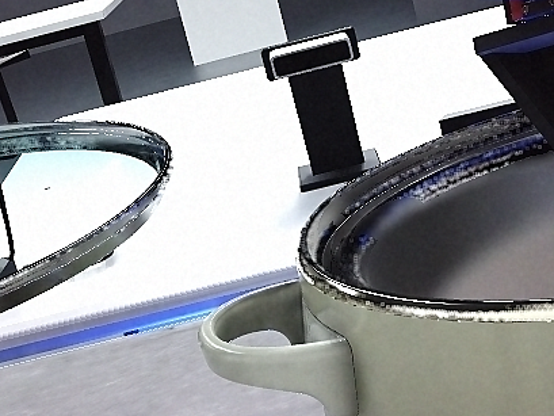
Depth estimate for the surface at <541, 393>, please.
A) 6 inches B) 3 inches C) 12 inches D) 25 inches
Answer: C
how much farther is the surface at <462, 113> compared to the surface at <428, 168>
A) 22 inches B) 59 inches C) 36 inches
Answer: A
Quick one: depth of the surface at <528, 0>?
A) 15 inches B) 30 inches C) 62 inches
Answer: A
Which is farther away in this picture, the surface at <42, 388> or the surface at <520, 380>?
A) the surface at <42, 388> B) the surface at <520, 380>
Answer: A
